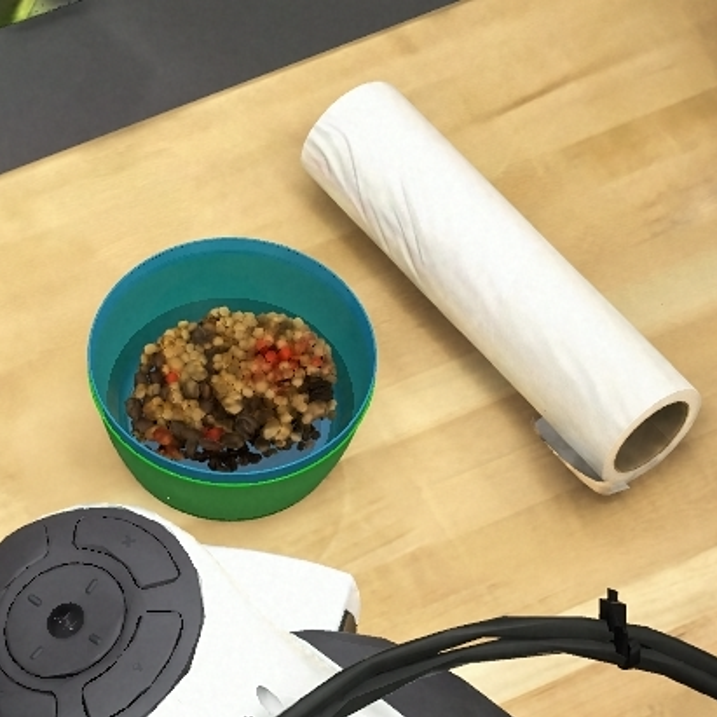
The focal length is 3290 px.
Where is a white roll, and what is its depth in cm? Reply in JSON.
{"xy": [569, 344], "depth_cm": 135.0}
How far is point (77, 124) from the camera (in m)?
2.739
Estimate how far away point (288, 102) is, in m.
1.489
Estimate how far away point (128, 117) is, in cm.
274.3
